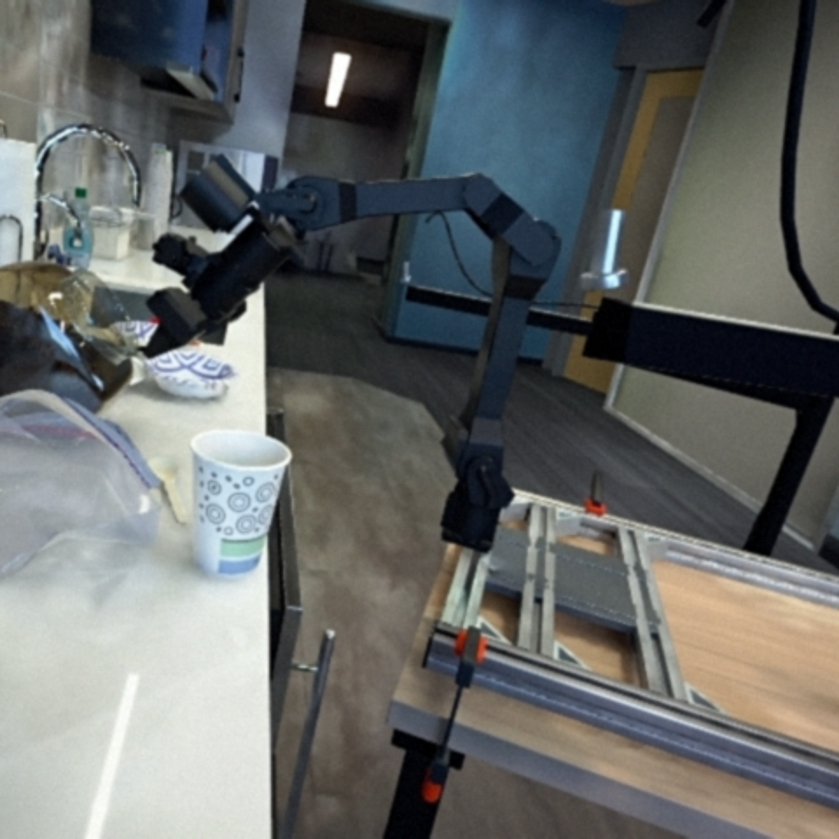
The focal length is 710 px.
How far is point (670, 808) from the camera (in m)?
0.598
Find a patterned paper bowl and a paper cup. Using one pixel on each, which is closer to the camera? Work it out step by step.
Patterned paper bowl: pixel (186, 376), depth ≈ 117.3 cm
Paper cup: pixel (247, 464), depth ≈ 66.3 cm
Comparison: 66.3 < 117.3
Closer: paper cup
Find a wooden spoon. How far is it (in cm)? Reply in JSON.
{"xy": [159, 469], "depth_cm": 81.6}
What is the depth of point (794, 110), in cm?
27.4
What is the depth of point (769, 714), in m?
0.734
